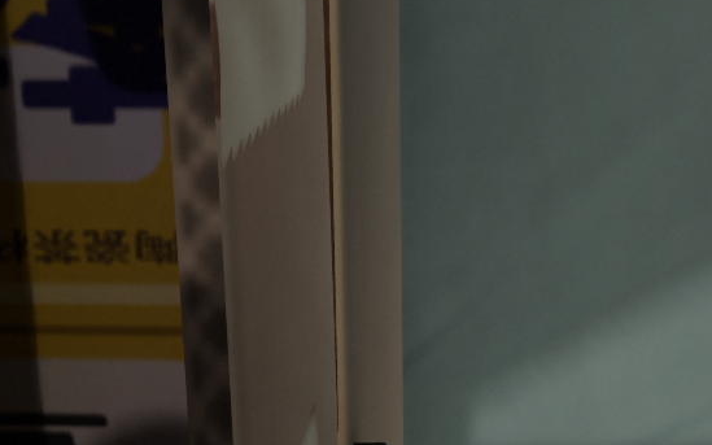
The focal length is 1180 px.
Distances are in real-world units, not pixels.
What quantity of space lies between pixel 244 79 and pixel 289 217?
0.075 feet

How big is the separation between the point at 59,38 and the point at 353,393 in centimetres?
6.7

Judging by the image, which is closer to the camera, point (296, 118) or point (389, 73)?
point (296, 118)

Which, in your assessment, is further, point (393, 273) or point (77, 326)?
point (393, 273)

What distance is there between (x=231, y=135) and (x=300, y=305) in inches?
1.29

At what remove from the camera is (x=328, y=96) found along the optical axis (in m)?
0.126

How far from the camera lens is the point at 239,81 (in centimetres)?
8.1

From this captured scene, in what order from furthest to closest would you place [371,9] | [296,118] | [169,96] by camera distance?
[371,9] → [296,118] → [169,96]

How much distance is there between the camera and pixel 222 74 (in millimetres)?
76

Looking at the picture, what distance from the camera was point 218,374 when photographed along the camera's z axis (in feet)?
0.262

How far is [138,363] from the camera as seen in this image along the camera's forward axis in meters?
0.184

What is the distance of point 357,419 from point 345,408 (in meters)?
0.017

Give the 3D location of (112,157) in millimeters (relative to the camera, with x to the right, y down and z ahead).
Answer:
(-36, -10, 176)

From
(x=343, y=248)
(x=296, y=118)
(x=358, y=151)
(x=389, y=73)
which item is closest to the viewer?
(x=296, y=118)

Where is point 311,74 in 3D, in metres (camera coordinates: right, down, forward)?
(-0.004, -0.014, 0.116)

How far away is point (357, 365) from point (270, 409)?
6.6 centimetres

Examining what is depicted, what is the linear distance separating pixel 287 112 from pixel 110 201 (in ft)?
0.274

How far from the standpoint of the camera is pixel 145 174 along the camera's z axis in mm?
176

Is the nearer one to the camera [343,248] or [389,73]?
[343,248]

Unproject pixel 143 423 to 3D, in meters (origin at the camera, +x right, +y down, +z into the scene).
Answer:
(-0.033, 0.031, 0.186)

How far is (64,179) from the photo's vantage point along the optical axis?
0.178 metres

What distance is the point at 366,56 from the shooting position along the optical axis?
0.174 metres

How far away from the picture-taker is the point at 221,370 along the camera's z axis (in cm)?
8.0
